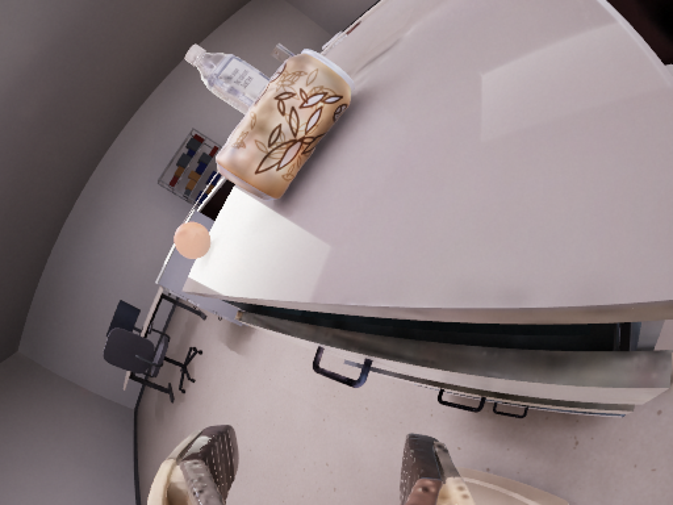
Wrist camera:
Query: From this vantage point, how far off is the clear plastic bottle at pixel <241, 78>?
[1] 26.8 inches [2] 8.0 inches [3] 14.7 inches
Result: 3
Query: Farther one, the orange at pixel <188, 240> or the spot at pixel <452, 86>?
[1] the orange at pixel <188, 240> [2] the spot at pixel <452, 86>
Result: 1
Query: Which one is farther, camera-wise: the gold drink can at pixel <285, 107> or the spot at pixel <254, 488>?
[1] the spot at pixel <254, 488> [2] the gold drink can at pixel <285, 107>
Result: 1
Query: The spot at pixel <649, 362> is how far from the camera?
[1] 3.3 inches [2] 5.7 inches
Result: 1
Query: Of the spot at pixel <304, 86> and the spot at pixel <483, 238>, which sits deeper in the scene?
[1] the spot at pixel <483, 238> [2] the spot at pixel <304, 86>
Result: 2
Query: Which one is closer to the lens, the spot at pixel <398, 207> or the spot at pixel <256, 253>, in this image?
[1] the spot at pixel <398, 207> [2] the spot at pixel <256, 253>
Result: 1
